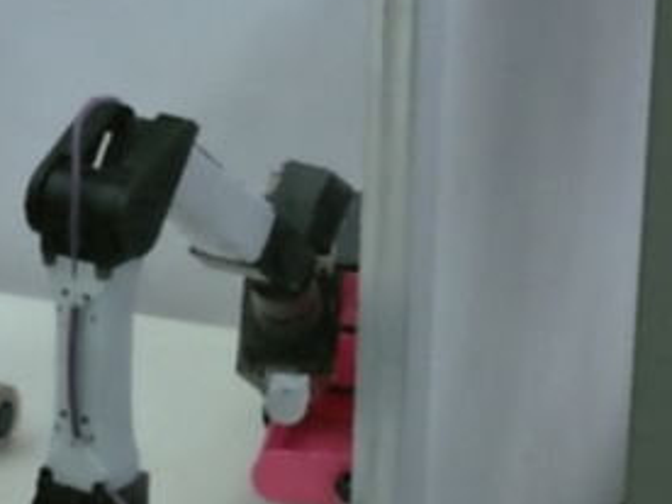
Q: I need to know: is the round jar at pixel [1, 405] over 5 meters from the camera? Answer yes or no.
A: No
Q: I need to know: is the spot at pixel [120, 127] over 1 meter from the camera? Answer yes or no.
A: Yes
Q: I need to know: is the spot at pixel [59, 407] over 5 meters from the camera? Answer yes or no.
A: No
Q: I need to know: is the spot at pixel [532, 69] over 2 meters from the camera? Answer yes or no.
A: Yes
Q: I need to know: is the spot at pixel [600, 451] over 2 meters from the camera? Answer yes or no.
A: Yes
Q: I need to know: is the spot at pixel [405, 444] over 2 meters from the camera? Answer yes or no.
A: Yes
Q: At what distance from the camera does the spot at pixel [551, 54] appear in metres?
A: 3.40 meters or so.
